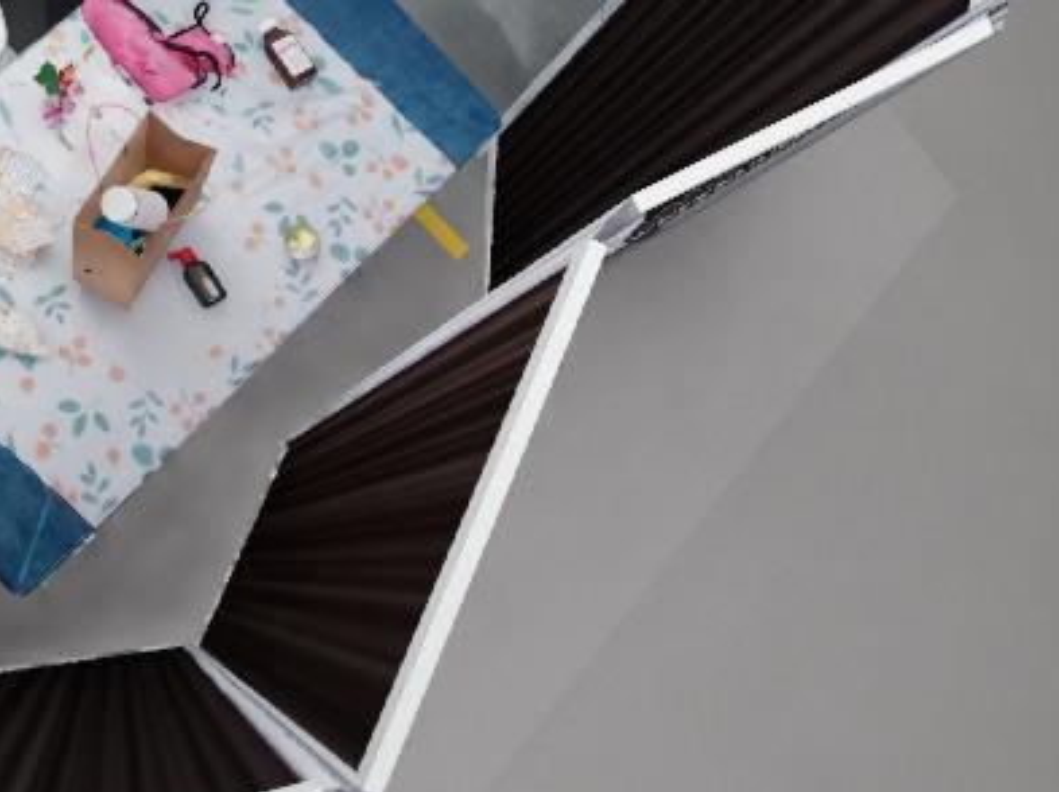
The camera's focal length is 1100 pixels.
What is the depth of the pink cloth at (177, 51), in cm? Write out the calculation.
Physical span: about 20.6 cm
Edges: (105, 51), (231, 51)
Span in the image = 231 - 105 = 126 px
Distance from the camera = focal length * physical span / span in the image = 1100 * 20.6 / 126 = 179.8 cm
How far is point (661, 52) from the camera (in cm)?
192.4
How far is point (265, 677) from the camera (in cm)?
148.6
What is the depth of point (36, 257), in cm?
175.6
